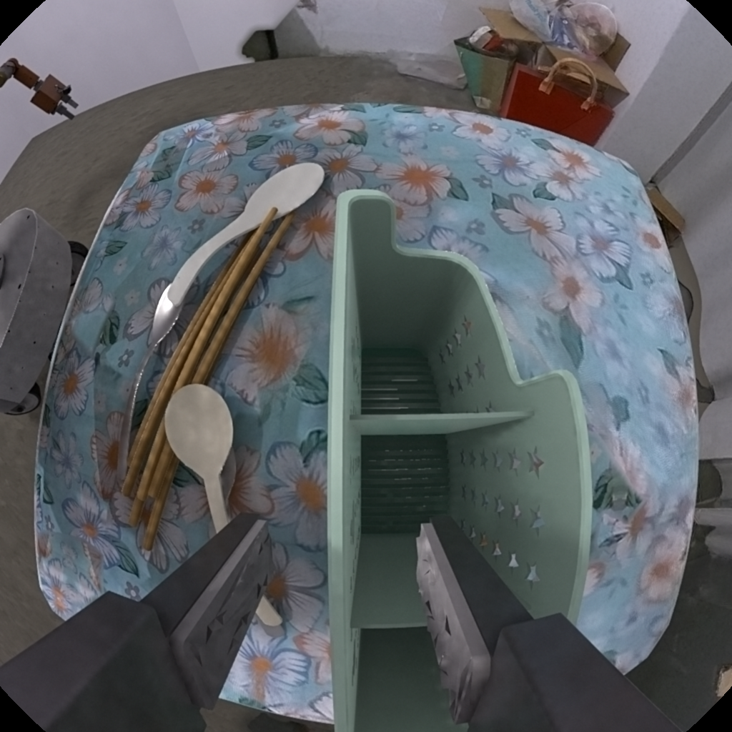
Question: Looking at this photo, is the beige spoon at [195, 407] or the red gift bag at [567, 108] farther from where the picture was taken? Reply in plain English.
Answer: The farther one is the red gift bag.

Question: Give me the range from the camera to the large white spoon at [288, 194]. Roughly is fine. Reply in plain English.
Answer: Estimated at 0.26 m.

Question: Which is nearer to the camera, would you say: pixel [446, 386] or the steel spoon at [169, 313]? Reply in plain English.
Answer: It looks like pixel [446, 386] is nearer.

